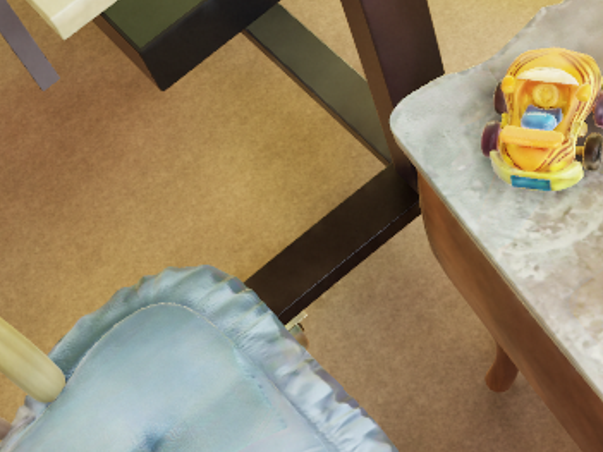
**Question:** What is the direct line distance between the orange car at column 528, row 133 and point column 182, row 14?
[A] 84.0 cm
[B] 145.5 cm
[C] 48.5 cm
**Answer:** A

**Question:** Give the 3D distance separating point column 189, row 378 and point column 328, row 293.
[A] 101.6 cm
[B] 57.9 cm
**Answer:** B

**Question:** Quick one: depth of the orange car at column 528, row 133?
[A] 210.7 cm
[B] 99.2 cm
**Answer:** B

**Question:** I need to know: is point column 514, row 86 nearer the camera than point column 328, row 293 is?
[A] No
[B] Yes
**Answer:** B

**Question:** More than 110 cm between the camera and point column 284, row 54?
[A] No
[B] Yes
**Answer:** B

